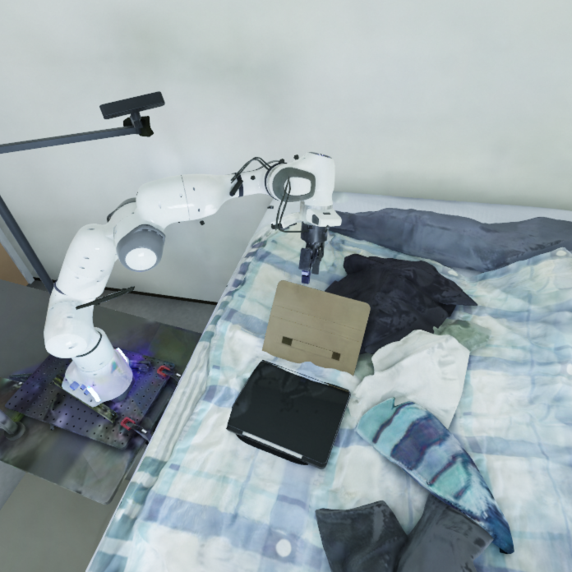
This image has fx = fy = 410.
1. What is the true 3D distance from the teal striped cloth @ 456,483 to the white cloth @ 400,368?
~302 mm
2. How far apart, point to point, are point 366,240 and the black tablet @ 290,409?
~746 mm
3. What's the depth to the white cloth @ 400,368?
~1095 mm
4. Does the teal striped cloth @ 456,483 fall at a range of less than 2000 mm from the camera? True or false?
true
5. depth of the black tablet @ 290,409
~1105 mm
6. Now find how far point 299,412 is from point 154,55.
~1481 mm
7. What's the camera depth reading for point 299,412?
~1099 mm
